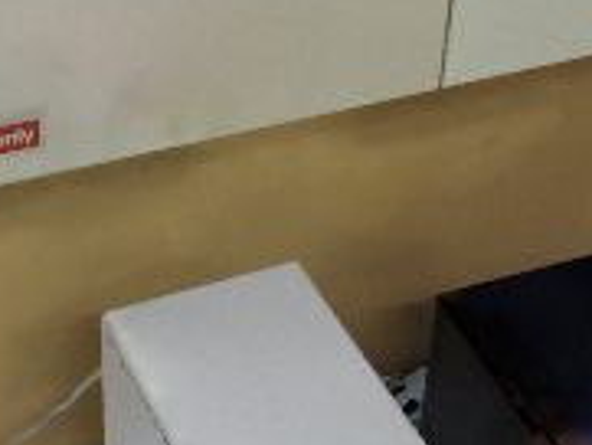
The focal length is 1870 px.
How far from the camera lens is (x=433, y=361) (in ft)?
5.641

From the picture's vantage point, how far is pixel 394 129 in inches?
68.90

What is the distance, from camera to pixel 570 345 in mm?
1637

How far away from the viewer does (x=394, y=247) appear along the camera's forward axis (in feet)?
6.073

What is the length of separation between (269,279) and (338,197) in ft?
0.730

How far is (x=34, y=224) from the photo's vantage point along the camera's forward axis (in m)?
1.644

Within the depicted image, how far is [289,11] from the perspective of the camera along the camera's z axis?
1203mm

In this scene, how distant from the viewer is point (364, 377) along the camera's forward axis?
1.490m

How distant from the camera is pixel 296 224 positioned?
1.776 m

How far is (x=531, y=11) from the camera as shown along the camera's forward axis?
1289 mm

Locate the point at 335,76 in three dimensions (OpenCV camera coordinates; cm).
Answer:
(2.6, -9.7, 125.4)

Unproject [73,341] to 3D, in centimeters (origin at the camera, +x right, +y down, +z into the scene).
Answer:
(-20.9, 11.2, 175.4)

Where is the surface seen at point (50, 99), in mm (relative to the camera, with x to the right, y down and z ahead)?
(-153, -77, 1170)
